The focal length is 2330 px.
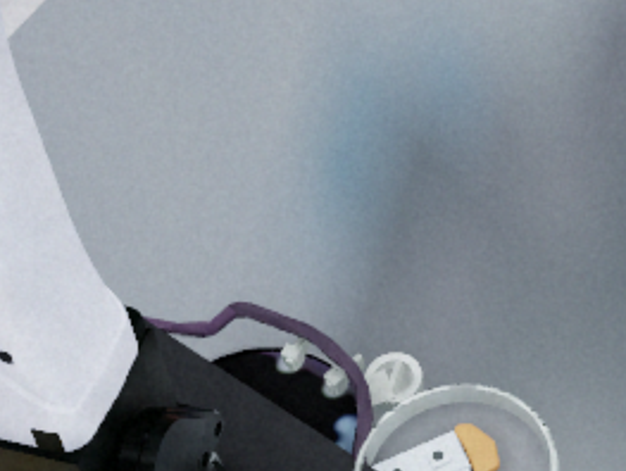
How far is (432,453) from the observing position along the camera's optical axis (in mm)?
931

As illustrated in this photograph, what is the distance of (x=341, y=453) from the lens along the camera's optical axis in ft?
3.085

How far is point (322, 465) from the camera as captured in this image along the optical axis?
939mm

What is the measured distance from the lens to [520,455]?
3.044 feet

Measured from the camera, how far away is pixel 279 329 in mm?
976

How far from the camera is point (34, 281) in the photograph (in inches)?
29.44

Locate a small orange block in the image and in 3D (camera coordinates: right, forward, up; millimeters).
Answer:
[484, 457], at (68, 925, -89)

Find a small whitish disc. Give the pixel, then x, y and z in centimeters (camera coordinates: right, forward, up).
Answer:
(389, 393), at (3.1, 95.1, -6.5)
